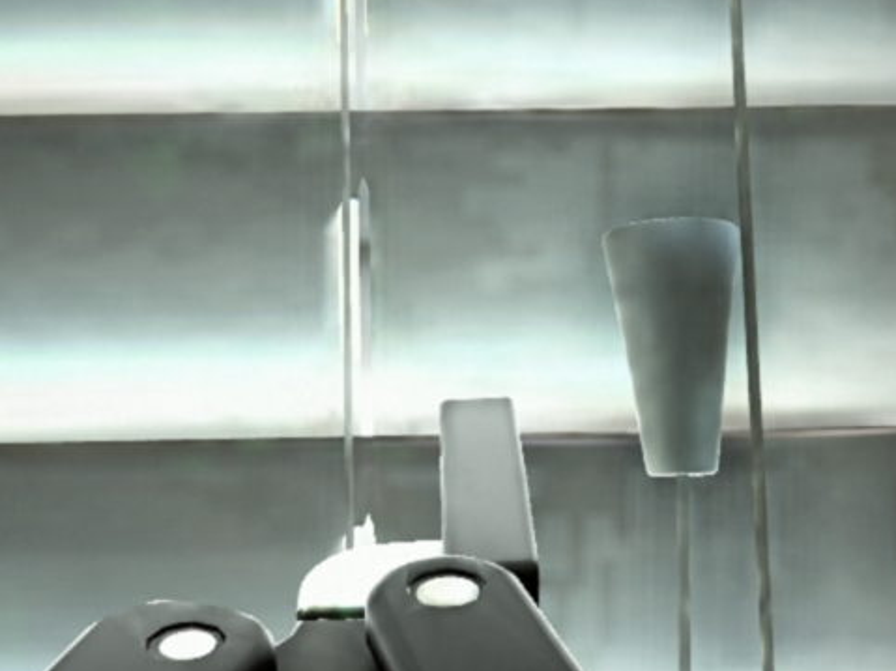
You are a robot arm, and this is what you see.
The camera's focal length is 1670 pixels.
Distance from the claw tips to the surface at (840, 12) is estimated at 3.7 in.
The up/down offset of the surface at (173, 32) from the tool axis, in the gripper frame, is 1.3 in up.
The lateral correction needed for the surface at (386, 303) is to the left.
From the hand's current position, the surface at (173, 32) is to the left.
